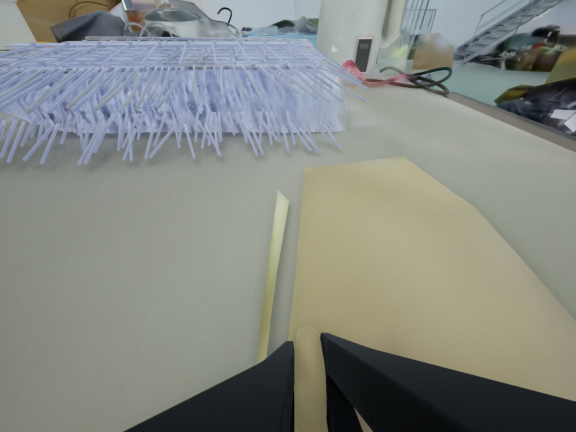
the thin looped cord at <412, 76> observed depth: 540mm.
which farther pixel <506, 359> or pixel <204, 82>: Pixel <204, 82>.
pixel <317, 409> distance from lens: 67mm.
viewer distance to pixel <191, 148>: 217mm.
pixel <379, 210> observed depth: 158mm.
pixel <477, 263> distance from viewpoint: 120mm.
sensor-to-pixel <313, 309> distance: 103mm.
